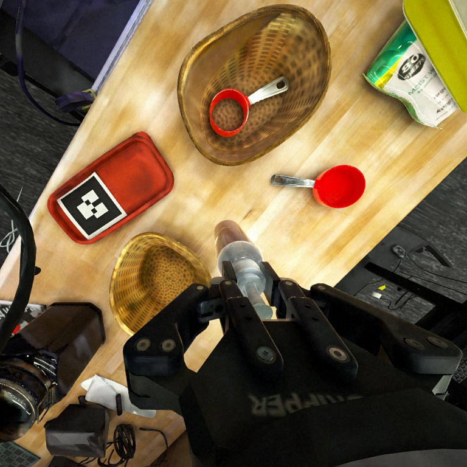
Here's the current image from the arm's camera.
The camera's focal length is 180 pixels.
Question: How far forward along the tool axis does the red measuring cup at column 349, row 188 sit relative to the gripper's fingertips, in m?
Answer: 0.196 m

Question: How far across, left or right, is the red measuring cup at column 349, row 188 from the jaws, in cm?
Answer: 23.0 cm right

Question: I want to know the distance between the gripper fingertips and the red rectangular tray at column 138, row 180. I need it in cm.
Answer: 28.1 cm

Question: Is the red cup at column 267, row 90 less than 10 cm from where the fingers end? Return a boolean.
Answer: false

